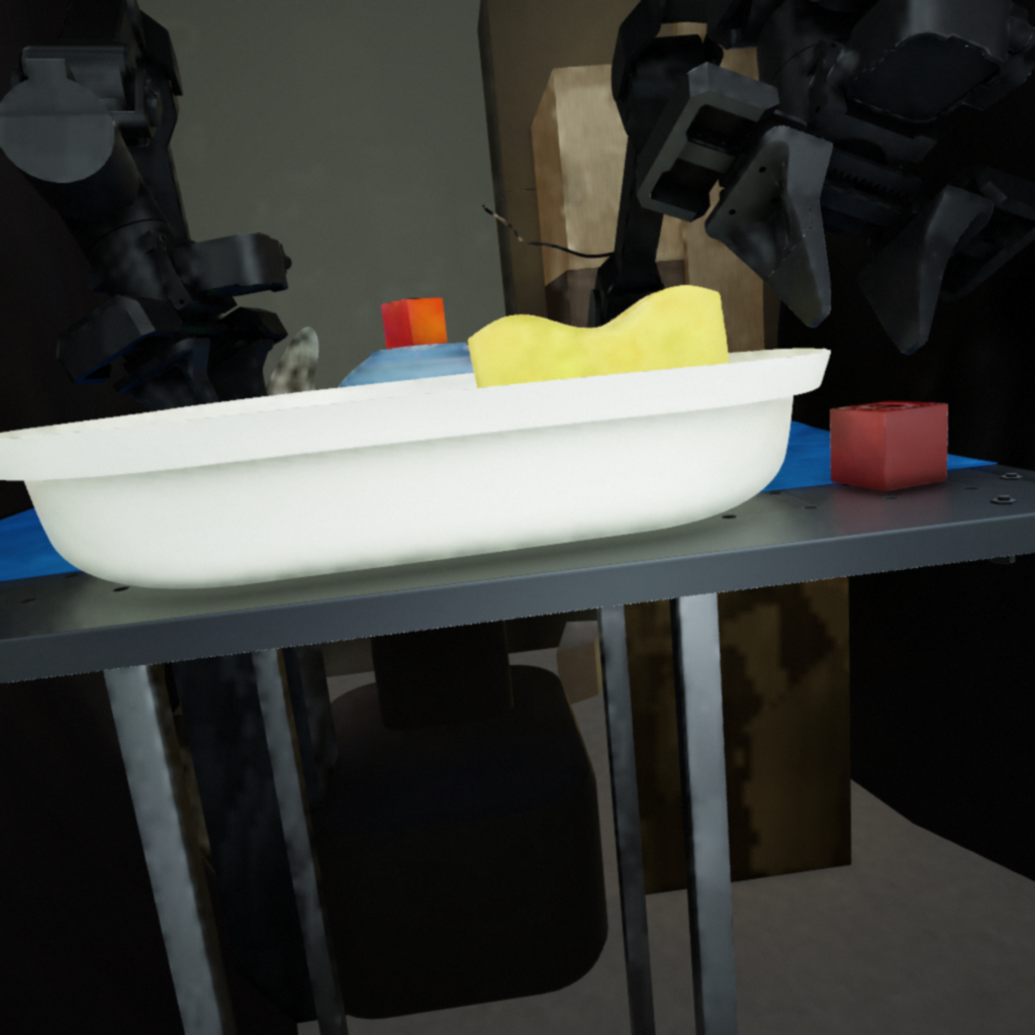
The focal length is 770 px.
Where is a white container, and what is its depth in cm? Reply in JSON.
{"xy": [620, 466], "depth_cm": 23.1}
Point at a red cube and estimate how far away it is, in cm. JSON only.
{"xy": [868, 458], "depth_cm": 28.8}
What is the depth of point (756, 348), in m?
1.402
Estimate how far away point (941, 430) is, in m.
0.286
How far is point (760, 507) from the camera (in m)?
0.281
